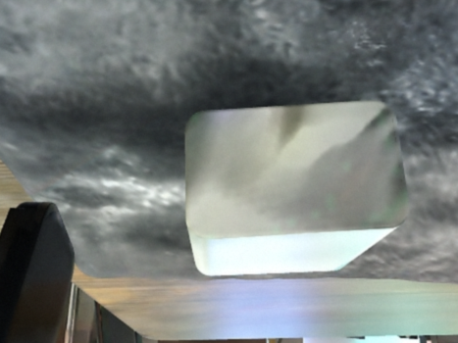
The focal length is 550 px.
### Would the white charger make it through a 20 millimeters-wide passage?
no

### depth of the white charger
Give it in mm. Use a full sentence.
In camera coordinates, the white charger has a depth of 92 millimeters.

